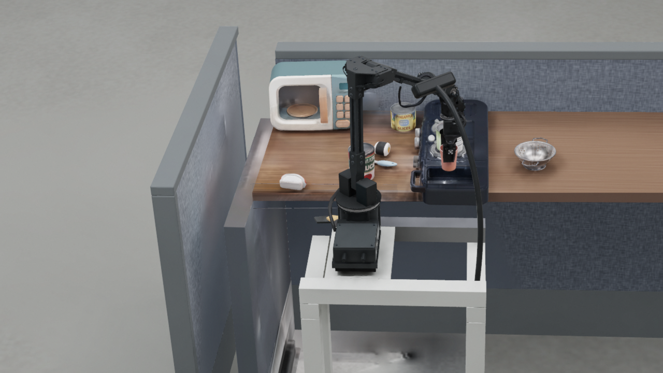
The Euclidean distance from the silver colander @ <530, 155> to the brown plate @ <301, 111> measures 2.0 feet.
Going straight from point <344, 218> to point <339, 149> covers 1.4 feet.
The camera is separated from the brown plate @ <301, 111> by 11.1 feet.
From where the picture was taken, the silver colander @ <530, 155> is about 10.4 feet away.
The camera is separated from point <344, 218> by 9.4 feet.
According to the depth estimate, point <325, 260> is 9.6 feet from the camera.
